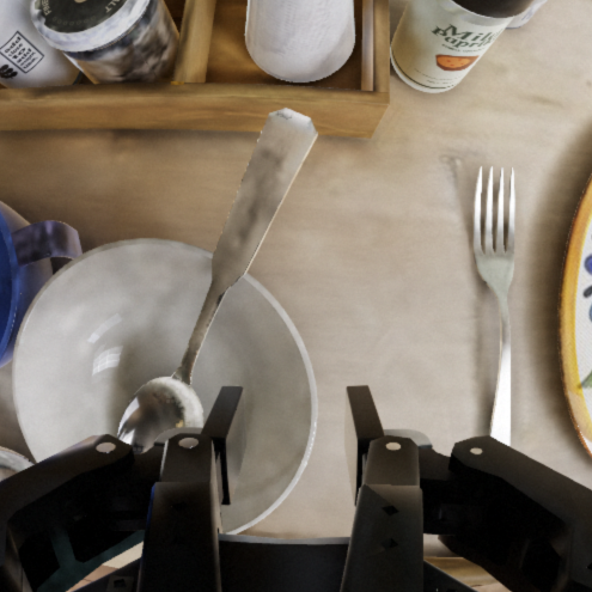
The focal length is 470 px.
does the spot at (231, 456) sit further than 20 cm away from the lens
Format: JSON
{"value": false}
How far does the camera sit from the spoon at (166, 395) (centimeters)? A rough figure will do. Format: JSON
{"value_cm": 22}
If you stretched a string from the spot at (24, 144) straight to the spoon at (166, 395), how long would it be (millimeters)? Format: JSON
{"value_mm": 173}
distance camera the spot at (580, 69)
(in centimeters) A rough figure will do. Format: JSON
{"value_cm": 24}
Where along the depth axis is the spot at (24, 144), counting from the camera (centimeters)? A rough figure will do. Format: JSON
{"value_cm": 24}
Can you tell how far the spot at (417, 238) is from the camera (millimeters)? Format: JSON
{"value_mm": 248}
